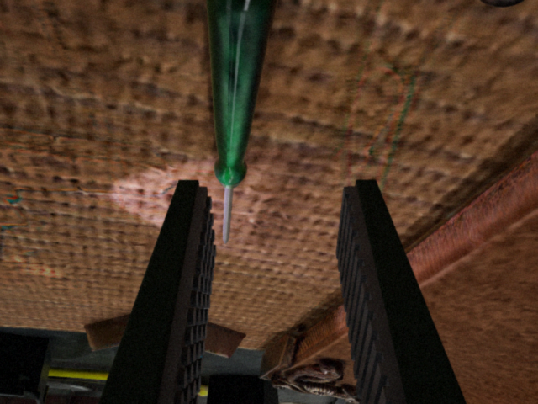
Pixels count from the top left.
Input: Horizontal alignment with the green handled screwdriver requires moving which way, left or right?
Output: left
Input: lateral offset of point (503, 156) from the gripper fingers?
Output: 0.100 m right
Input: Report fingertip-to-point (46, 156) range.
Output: 0.153 m
